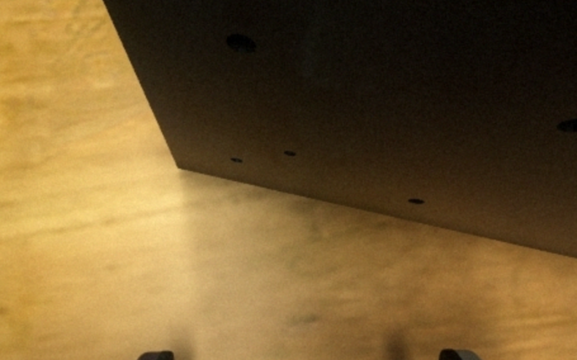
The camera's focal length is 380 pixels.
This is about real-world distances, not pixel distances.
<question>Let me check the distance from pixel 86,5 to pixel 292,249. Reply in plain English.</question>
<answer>Around 4.2 inches, point to point.</answer>
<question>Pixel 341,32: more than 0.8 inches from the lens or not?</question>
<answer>Yes.</answer>
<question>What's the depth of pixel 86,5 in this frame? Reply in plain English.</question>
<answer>Approximately 5.1 inches.</answer>
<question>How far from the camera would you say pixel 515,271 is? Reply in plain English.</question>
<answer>It's 4.9 inches away.</answer>
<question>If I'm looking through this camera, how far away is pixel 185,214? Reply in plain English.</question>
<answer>4.5 inches or so.</answer>
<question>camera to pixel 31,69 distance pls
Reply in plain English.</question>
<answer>Around 4.7 inches.</answer>
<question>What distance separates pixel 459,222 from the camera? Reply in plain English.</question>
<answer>I'd estimate 4.5 inches.</answer>
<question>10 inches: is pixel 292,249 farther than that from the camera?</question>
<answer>No.</answer>
